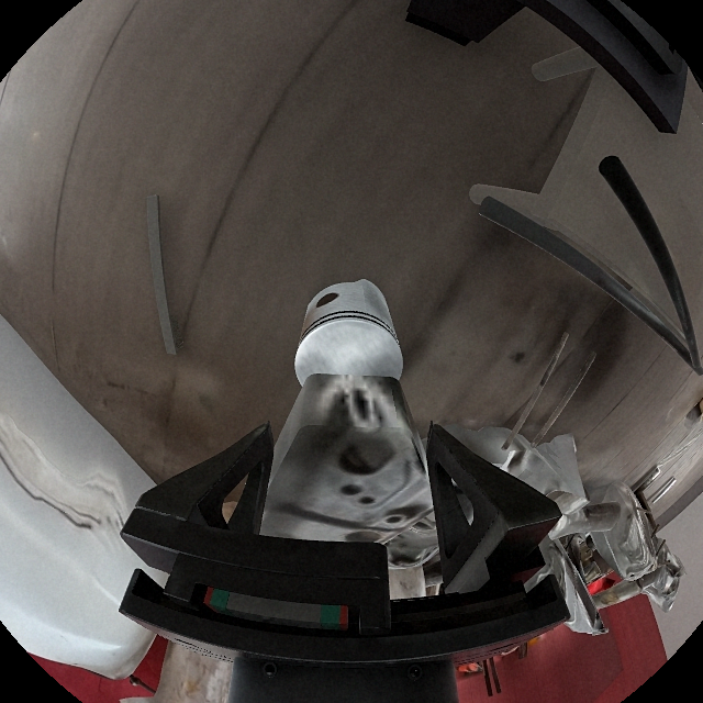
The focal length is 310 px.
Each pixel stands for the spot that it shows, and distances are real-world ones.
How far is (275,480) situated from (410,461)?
6.1cm

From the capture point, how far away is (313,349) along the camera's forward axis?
0.553 feet

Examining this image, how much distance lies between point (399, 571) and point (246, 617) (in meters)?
0.507

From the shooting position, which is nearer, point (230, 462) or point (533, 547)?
point (533, 547)

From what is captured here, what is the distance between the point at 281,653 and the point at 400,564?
1.211ft

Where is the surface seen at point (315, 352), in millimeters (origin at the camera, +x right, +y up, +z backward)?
(-20, 0, -169)

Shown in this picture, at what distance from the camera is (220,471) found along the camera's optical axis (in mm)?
86

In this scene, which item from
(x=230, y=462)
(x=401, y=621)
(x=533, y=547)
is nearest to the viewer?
(x=401, y=621)

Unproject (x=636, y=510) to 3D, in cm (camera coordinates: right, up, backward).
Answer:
(62.6, -34.9, -39.3)

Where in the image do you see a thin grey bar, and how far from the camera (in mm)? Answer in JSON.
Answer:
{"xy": [164, 319], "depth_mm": 225}

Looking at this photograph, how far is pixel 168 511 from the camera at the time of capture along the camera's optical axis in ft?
0.204

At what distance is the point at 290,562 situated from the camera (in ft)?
0.172

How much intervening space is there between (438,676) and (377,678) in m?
0.016

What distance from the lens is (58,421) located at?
0.750 feet

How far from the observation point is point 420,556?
32.5 cm

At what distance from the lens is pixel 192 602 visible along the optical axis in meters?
0.042

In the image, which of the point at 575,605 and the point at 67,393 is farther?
the point at 575,605

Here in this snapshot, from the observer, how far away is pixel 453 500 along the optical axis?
0.113 metres
